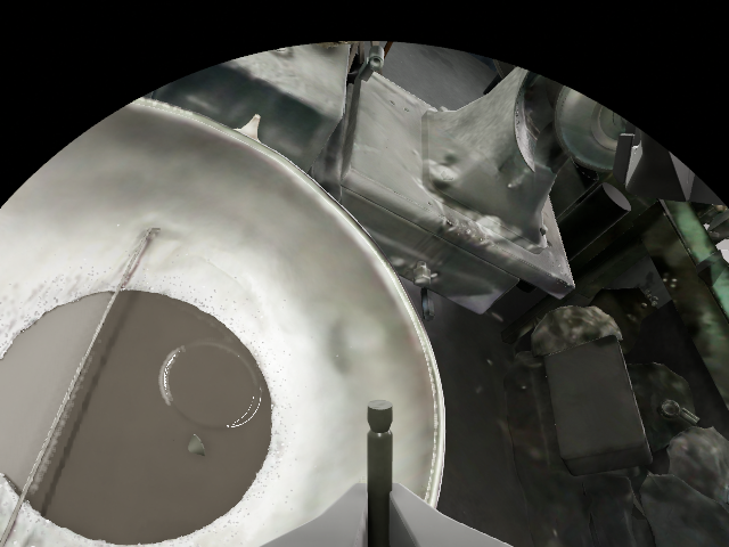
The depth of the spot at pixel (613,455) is 5.0 ft.
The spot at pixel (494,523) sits 5.2 ft from the camera.
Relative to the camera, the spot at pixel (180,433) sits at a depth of 1.1 ft.
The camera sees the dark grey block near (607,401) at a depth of 5.2 ft.
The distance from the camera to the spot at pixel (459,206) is 2.1 ft.
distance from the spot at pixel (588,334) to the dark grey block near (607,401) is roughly 0.9 ft
